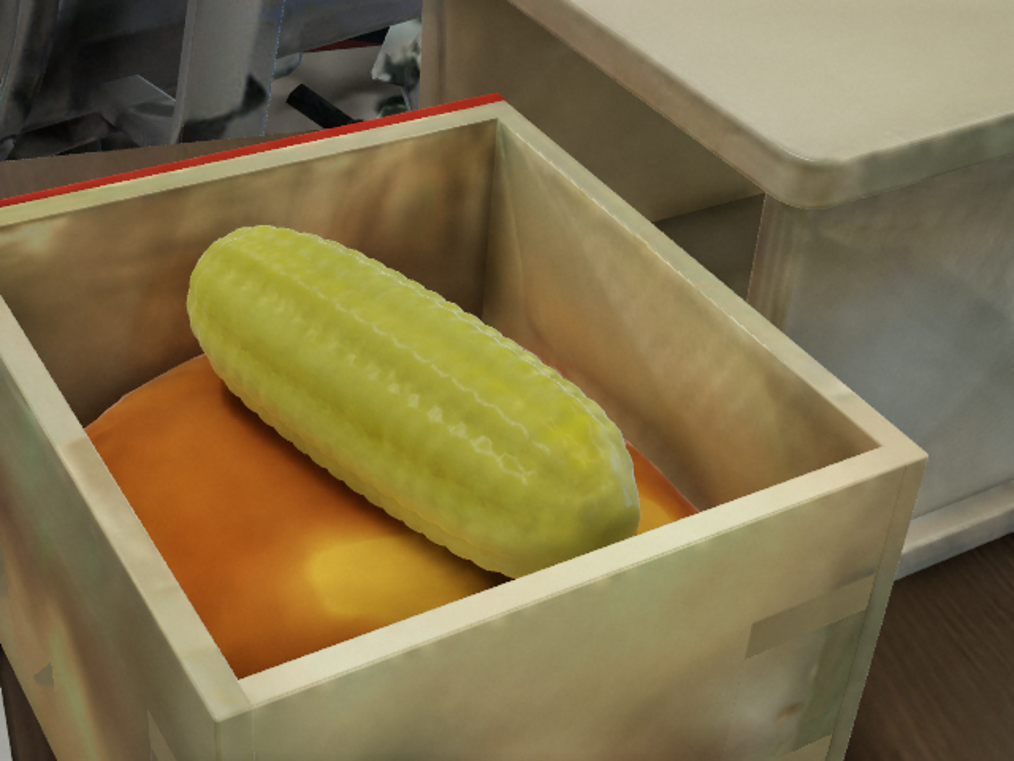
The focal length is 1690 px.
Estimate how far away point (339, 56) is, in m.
2.09
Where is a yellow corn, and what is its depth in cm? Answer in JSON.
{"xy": [507, 479], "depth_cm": 24.3}
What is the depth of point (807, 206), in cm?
28.1
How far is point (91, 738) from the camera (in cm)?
27.0
